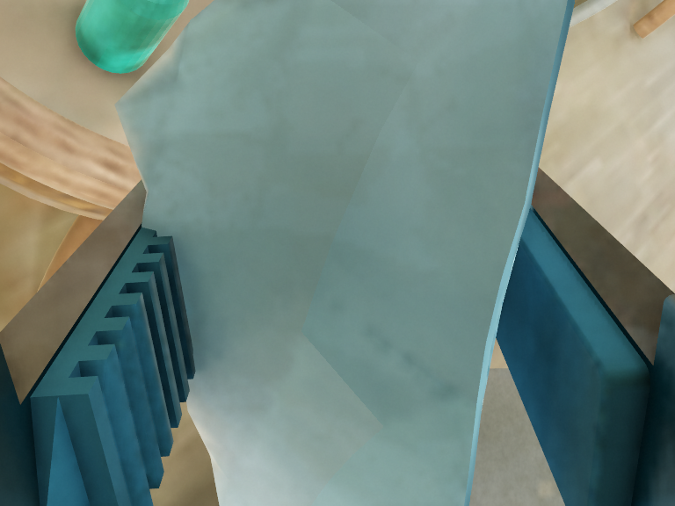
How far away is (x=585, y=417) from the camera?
0.047 m

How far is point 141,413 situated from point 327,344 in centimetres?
1.6

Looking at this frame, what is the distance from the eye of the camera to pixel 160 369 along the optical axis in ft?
0.207

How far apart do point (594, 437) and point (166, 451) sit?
0.122 ft

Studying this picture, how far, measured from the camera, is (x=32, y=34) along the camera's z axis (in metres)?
0.376

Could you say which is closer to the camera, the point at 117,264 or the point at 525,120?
the point at 525,120

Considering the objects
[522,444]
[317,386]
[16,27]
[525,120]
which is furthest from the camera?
[522,444]

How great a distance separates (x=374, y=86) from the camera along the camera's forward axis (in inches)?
1.80

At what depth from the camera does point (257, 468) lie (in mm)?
73

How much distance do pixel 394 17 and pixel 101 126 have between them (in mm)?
375

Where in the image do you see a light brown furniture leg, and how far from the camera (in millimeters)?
(642, 27), 1520 millimeters

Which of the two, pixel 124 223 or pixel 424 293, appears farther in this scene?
pixel 124 223

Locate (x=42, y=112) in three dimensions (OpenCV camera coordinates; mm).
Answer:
(-161, -76, 370)

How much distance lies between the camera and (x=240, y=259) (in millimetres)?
64

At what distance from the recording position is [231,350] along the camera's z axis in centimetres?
6.9

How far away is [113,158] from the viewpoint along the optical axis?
1.264 ft

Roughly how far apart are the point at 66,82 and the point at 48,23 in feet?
0.114

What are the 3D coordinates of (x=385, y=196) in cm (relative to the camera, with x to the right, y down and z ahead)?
(0.3, -0.4, 4.8)
